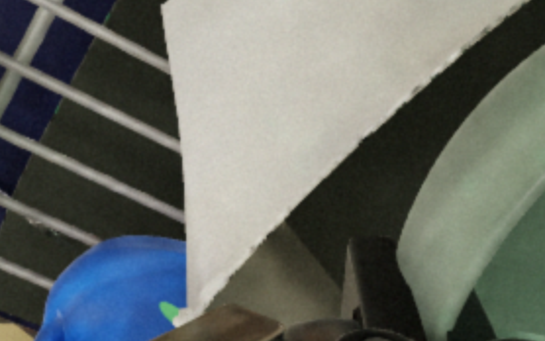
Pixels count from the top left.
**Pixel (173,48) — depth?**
It's 25.3 cm away.

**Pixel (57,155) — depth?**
It's 29.9 cm away.

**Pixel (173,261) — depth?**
It's 28.8 cm away.

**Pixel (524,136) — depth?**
It's 14.0 cm away.

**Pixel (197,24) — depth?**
It's 25.1 cm away.

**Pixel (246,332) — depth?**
It's 12.0 cm away.

